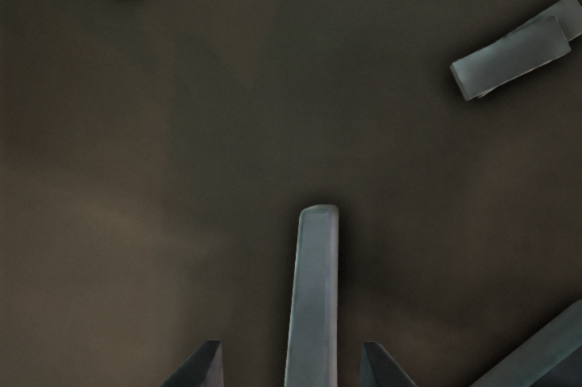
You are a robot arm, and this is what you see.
Relative to my fingertips, how far to the side is the small grey block seen at (538, 39)? In cm, please. Roughly is fine.
Answer: right by 6
how to center the jaws on the spot at (175, 30)? left or right, up or down, how much
In cm, please. Roughly is fine.
Answer: left by 3 / up by 5
Is the closest approach of the TCP's axis to the spot at (97, 268) within 3.3 centimetres? Reply YES or NO.
Answer: NO
whats the distance gripper tips -> the spot at (176, 269)
In cm, please. Roughly is fine.
Answer: 5
